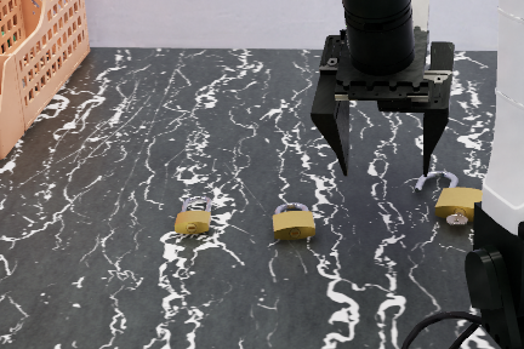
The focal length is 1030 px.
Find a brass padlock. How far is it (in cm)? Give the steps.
Position in the image: (303, 226)
Edges: (273, 221), (314, 221)
Span in pixels = 314 − 273 = 41 px
Actual span ≈ 3.7 cm
Distance from the camera = focal length × actual span / span in pixels = 1030 × 3.7 / 41 = 93.0 cm
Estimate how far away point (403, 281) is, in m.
0.873
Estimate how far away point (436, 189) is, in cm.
102.4
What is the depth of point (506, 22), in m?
0.607
